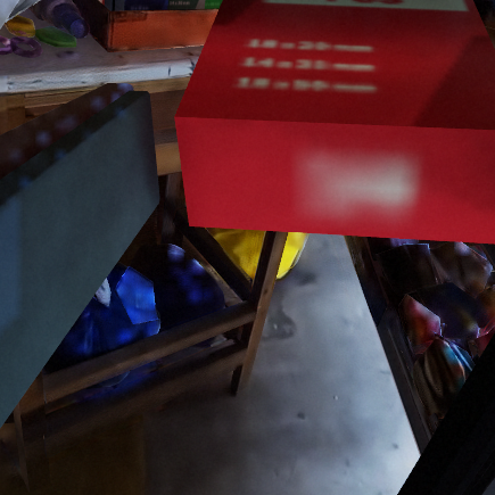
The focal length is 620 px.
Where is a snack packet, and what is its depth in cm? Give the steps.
Position in the image: (398, 266)
Edges: (384, 275), (432, 260)
Size in the image = √((432 - 384)² + (275 - 260)²) = 50 px
True size ≈ 8.6 cm
Distance from the camera = focal length × true size / size in the image = 620 × 8.6 / 50 = 106.6 cm
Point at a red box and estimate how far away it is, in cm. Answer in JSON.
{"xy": [306, 71], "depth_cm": 10.2}
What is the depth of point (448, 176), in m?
0.095
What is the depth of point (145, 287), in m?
1.024
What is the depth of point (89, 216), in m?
0.076
